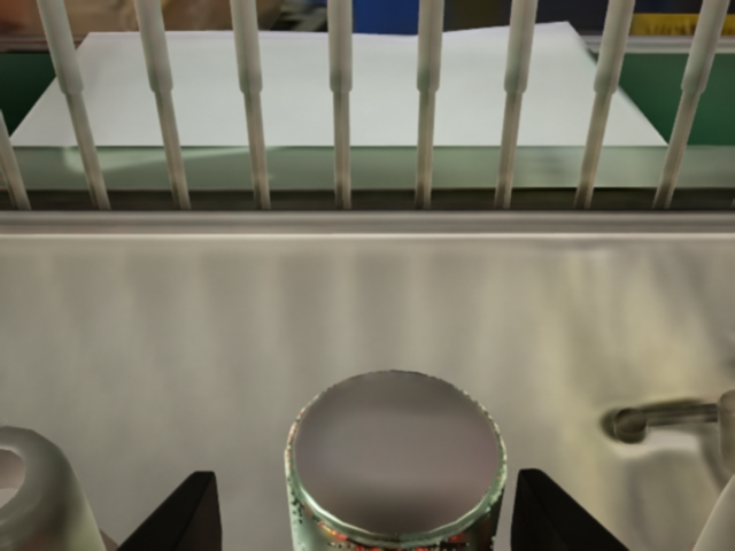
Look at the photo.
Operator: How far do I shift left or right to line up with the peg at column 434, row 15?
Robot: 4.3 cm to the right.
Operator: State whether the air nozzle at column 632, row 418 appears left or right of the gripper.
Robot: Right.
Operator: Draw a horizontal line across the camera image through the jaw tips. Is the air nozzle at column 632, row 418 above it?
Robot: Yes.
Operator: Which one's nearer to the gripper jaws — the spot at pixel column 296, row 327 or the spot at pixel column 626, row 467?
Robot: The spot at pixel column 626, row 467.
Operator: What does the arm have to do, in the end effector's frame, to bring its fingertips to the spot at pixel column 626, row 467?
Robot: 11.8 cm to the right, 15.9 cm down and 18.0 cm forward.
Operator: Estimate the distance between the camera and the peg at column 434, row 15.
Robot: 41.7 cm.
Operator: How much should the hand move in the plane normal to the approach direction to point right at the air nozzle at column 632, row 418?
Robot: 12.4 cm to the right and 14.4 cm down.
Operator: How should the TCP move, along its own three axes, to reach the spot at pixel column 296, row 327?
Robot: 3.3 cm to the left, 14.3 cm down and 27.4 cm forward.
